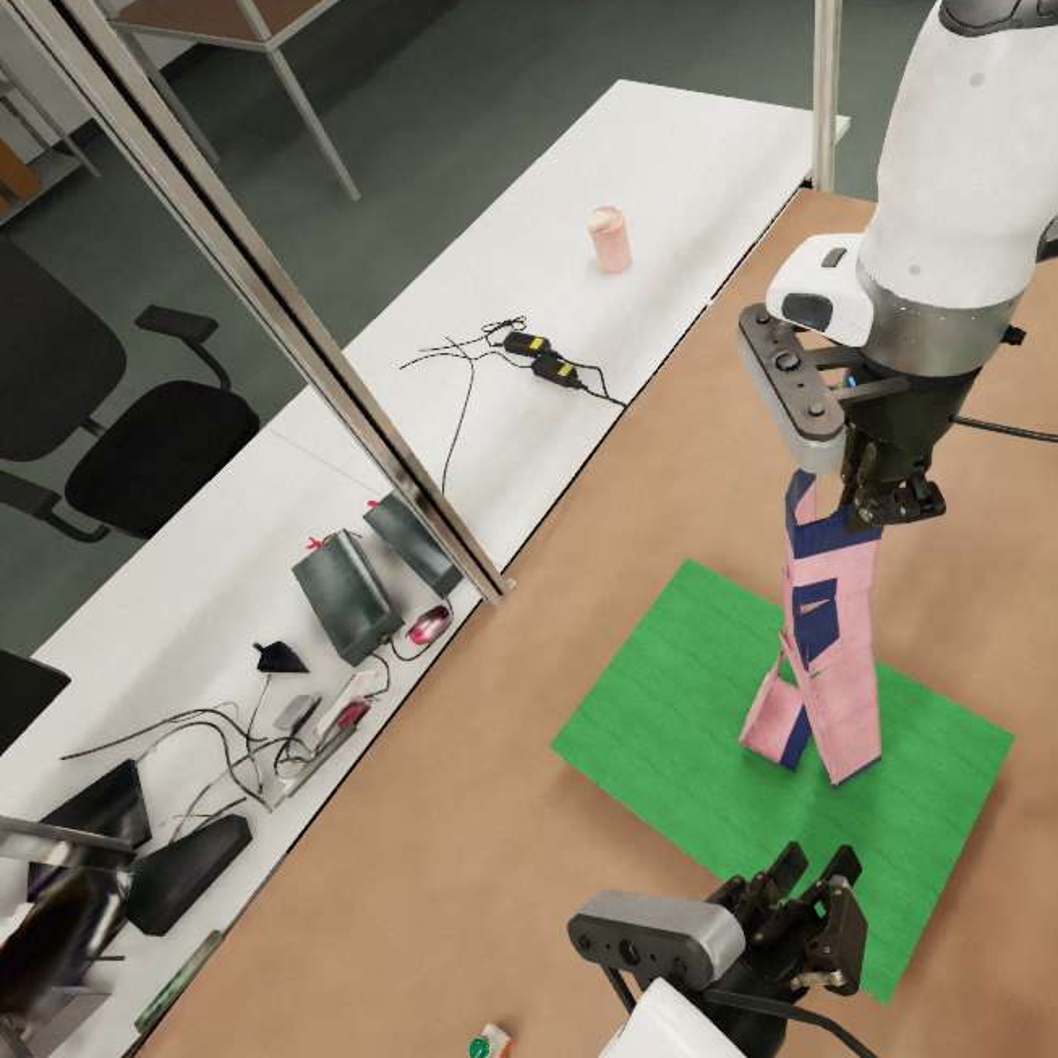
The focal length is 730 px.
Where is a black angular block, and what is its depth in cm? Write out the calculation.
Position in the image: (167, 896)
Opposite edges: (163, 847), (207, 888)
Apparent span = sqrt((207 - 163)^2 + (888 - 847)^2) = 60 px
Physical span: about 9.6 cm
Depth = focal length * physical span / apparent span = 730 * 9.6 / 60 = 116.8 cm
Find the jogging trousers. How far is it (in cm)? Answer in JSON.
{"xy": [775, 710], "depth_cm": 100.1}
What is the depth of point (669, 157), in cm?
192.2
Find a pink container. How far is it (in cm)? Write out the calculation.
Position in the image: (603, 230)
Opposite edges: (601, 207), (622, 273)
Apparent span = sqrt((622 - 601)^2 + (273 - 207)^2) = 69 px
Physical span: about 14.9 cm
Depth = focal length * physical span / apparent span = 730 * 14.9 / 69 = 157.6 cm
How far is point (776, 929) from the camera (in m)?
0.47
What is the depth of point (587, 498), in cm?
137.9
